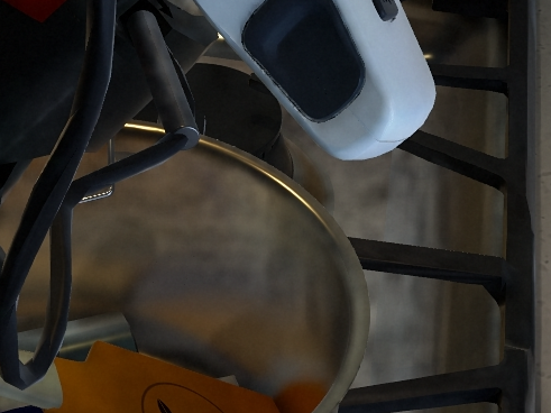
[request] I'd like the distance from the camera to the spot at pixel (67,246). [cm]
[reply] Around 38.3 cm.
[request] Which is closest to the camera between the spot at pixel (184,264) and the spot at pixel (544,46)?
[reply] The spot at pixel (184,264).
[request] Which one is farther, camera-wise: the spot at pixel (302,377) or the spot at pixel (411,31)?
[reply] The spot at pixel (302,377).
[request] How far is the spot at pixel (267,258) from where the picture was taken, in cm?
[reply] Around 65.4 cm.
